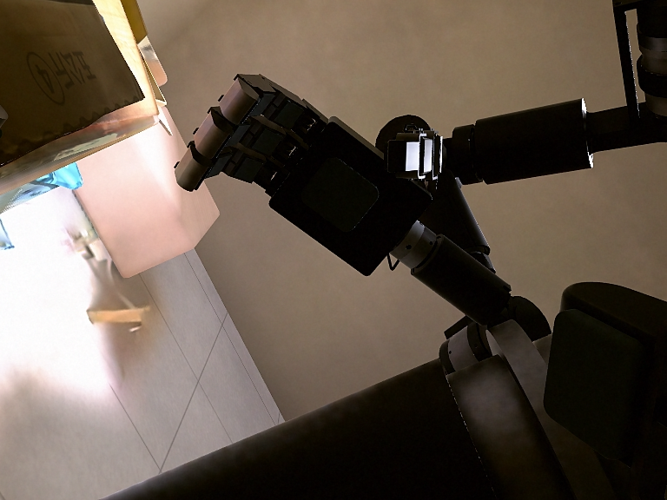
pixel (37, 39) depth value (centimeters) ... 28
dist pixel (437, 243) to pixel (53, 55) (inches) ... 17
